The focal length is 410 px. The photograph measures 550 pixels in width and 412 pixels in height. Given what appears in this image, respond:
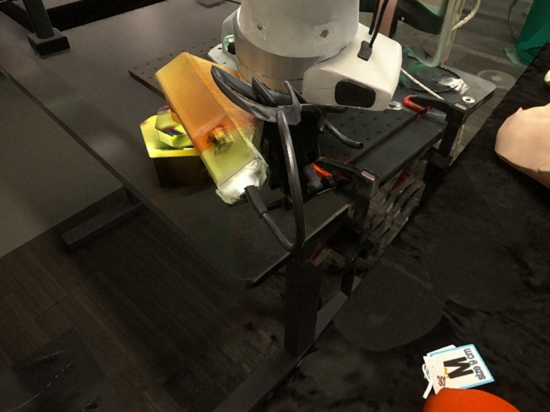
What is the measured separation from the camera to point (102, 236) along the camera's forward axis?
159.8cm

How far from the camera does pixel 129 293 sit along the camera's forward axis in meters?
1.42

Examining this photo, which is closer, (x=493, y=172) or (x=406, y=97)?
(x=493, y=172)

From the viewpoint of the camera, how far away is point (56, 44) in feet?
2.68

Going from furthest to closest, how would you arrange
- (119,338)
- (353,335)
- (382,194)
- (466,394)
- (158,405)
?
(382,194), (119,338), (158,405), (353,335), (466,394)

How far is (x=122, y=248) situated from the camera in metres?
1.55

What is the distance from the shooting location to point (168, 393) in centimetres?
117.8

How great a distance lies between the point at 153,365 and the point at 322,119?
1140 mm

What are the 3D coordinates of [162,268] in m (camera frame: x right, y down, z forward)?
(-0.407, 0.226, 1.489)

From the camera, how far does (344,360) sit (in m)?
0.34

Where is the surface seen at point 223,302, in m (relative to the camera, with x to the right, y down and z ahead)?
(-0.175, 0.327, 1.388)

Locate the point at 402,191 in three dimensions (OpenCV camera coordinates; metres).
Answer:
(0.550, -0.063, 1.775)

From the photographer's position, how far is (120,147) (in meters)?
0.61

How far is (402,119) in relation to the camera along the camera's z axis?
2.076 ft

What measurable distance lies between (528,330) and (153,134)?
0.45 metres

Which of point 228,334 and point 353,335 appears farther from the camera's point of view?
point 228,334

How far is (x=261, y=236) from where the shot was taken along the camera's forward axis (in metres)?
0.48

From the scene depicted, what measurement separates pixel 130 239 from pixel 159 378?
1.888 feet

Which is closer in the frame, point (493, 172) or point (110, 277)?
point (493, 172)

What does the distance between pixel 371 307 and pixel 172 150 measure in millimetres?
294

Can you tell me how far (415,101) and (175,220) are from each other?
41.4cm

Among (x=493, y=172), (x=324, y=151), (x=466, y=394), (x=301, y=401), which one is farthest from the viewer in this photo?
(x=324, y=151)

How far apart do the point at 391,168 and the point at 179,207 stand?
0.29 meters
